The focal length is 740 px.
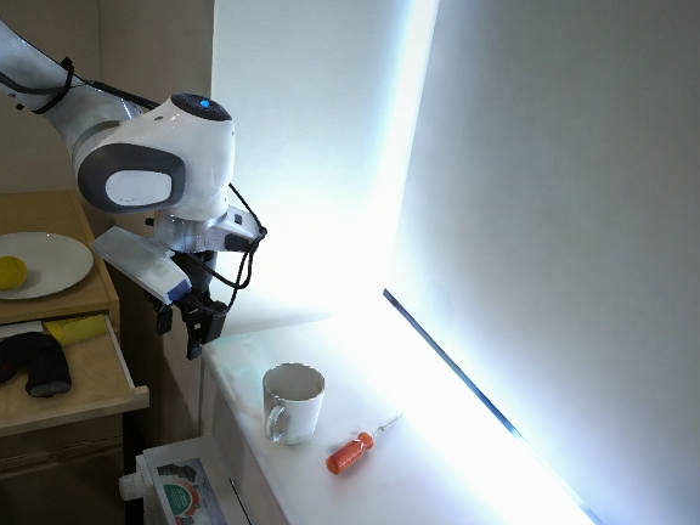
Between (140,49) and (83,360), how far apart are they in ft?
2.108

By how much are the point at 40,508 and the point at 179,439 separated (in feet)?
1.147

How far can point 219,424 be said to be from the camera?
1357 millimetres

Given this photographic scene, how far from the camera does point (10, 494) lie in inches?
63.08

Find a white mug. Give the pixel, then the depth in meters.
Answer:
(291,423), 1.119 meters

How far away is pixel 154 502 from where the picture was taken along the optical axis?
1284 mm

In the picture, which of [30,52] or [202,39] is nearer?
[30,52]

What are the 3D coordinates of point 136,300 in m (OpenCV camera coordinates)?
(-0.542, 0.097, 1.891)

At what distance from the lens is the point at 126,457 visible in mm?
2124

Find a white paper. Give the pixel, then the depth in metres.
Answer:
(4, 333), 1.415 metres

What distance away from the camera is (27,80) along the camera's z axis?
0.817 m

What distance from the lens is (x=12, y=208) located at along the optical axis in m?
1.788

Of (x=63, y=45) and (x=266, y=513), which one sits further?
(x=63, y=45)

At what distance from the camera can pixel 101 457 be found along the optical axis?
1665 millimetres

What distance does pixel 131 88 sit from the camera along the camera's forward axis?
5.431 feet

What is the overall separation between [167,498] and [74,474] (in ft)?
1.720

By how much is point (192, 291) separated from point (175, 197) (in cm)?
15.5

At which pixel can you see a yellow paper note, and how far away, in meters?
[58, 328], 1.459 meters

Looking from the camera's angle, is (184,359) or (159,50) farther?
(184,359)

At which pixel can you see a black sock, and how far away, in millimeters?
[0, 362], 1321 millimeters

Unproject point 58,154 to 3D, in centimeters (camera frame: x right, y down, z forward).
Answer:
(-79.7, -29.4, 204.5)

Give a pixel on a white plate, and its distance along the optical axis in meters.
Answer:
(48, 253), 1.613 meters
